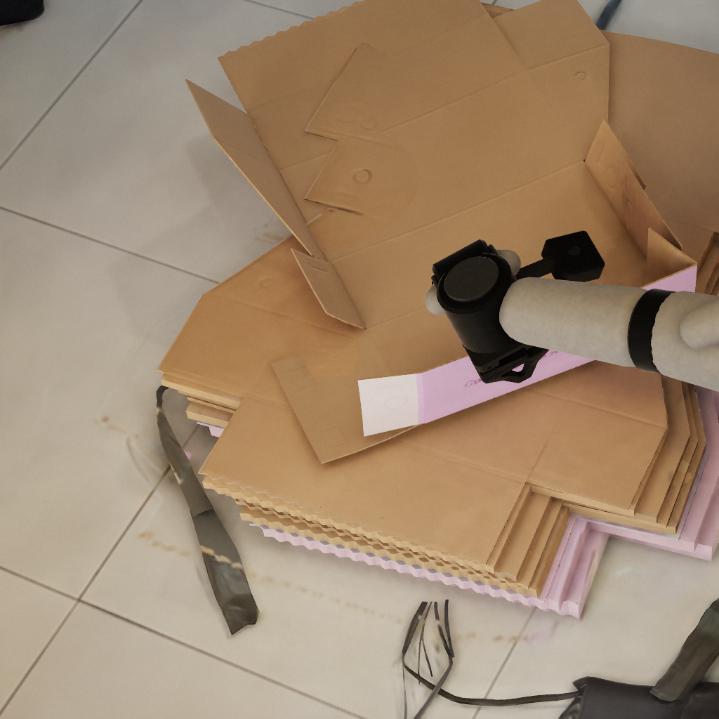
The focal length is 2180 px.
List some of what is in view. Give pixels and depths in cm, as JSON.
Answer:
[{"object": "dark grey strip", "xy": [236, 598], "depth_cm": 207.2}]

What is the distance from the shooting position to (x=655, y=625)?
2008 mm

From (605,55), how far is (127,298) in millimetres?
579

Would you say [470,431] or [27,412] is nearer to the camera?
[470,431]

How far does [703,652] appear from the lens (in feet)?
6.477

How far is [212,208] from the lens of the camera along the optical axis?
2407 millimetres

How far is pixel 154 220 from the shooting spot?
240.6 centimetres

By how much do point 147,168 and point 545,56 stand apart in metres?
0.465

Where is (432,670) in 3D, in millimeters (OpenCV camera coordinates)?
(68, 286, 2005)

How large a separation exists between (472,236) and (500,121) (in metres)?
0.162

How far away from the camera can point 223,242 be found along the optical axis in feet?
7.786

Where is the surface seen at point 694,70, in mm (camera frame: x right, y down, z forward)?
(361, -311, 2340)

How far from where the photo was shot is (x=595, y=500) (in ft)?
6.569

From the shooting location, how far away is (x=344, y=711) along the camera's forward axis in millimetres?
1988

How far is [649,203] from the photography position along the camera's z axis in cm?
208.3

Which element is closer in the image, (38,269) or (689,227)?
(689,227)

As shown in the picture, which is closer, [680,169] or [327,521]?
[327,521]

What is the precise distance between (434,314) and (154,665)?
17.42 inches
